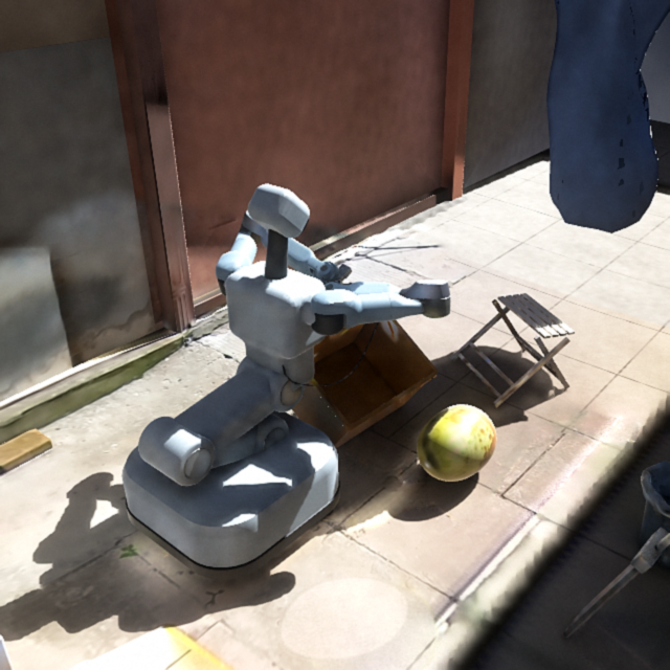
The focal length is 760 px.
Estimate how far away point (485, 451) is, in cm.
262.5
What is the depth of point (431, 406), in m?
3.109
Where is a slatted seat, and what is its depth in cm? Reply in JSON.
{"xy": [546, 327], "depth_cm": 307.5}
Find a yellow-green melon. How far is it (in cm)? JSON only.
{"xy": [463, 428], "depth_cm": 259.9}
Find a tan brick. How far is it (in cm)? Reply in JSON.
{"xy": [12, 456], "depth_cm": 282.6}
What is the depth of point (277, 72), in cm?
360.6
